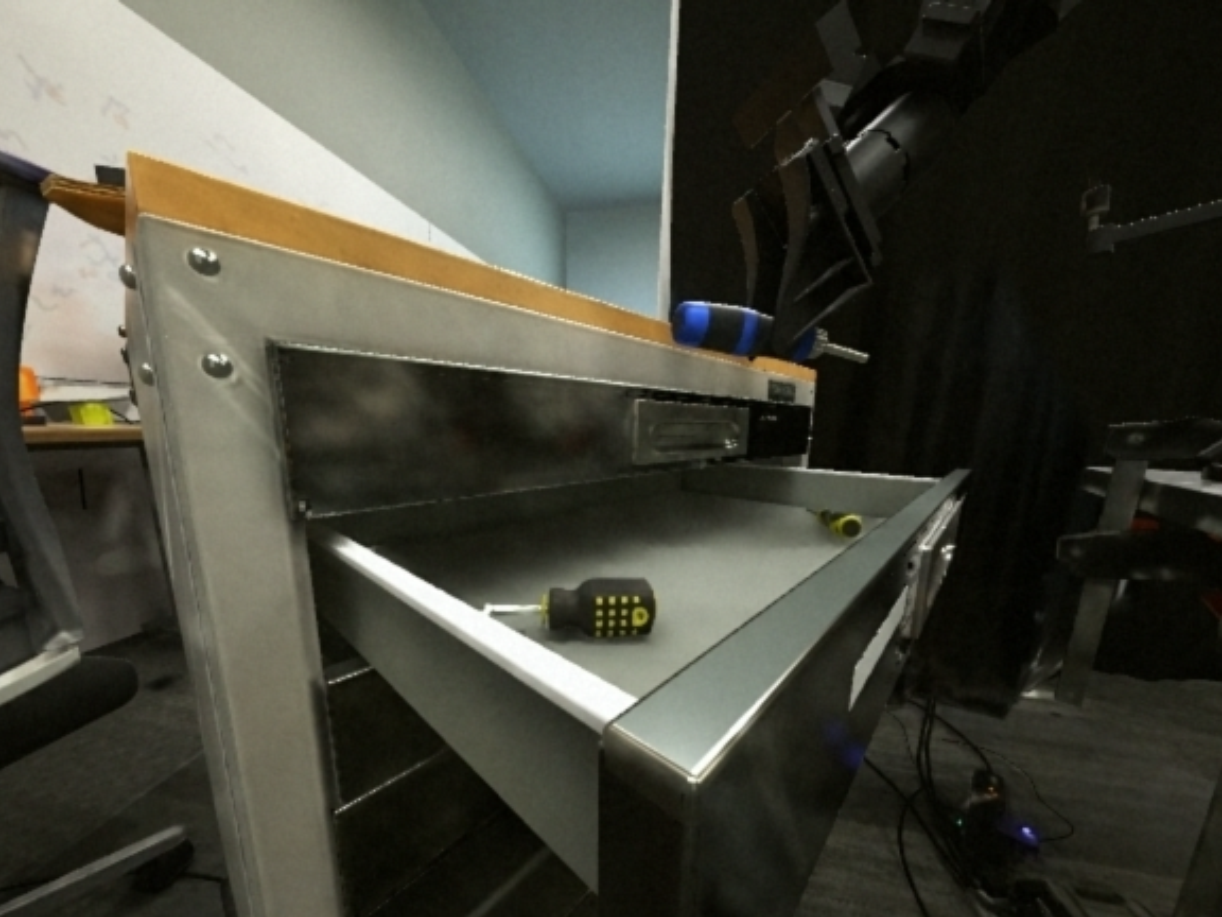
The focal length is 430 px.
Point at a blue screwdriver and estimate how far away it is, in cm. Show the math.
Pixel: (741, 340)
Endpoints: (672, 323), (769, 335)
Size in the image = √((769 − 672)² + (335 − 323)²) = 98 px
Actual size ≈ 7.4 cm
Distance from the camera = focal length × actual size ÷ size in the image = 430 × 7.4 ÷ 98 = 32.5 cm
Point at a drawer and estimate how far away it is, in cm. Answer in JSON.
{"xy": [404, 431], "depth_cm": 21.1}
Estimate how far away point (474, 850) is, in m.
0.29
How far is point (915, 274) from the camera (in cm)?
111.4
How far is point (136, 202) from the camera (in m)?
0.15
